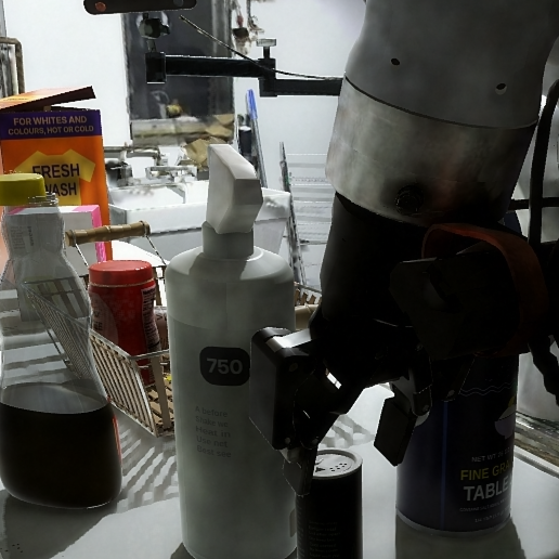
The vector from the spot at x=429, y=523 to the clear bottle located at x=77, y=455 has a length of 26 cm.
Comparing the spot at x=336, y=205 and the small dark shaker located at x=321, y=516, the more distant object is the small dark shaker located at x=321, y=516.
The clear bottle located at x=77, y=455 is at a depth of 61 cm.
Relative to the camera, the spot at x=277, y=347 sits at a depth of 39 cm.
Of the spot at x=375, y=90 and the spot at x=429, y=523, the one nearer the lens is the spot at x=375, y=90.
From where the picture was taken, the spot at x=28, y=420 is about 61 cm away.
From where the picture was taken, the spot at x=537, y=157 is about 34 cm away.
The estimated depth of the spot at x=308, y=81 from the camera is 146 cm.
